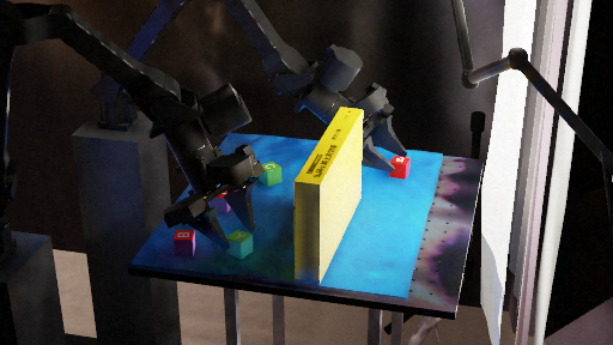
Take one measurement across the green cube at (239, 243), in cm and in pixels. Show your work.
True size ≈ 4.5 cm
Edge pixels: (239, 230), (239, 258)
Apparent size = 258 - 230 = 28 px
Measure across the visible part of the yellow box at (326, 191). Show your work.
True size ≈ 23.2 cm
Edge pixels: (324, 273), (329, 126)
Apparent size = sqrt((329 - 324)^2 + (273 - 126)^2) = 147 px
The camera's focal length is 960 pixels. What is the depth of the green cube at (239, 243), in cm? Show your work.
Distance from the camera = focal length * true size / apparent size = 960 * 4.5 / 28 = 154.3 cm
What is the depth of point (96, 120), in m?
1.96
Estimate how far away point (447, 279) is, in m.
1.44
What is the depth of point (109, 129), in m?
1.92
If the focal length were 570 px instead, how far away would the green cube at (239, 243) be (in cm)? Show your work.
Distance from the camera = focal length * true size / apparent size = 570 * 4.5 / 28 = 91.6 cm
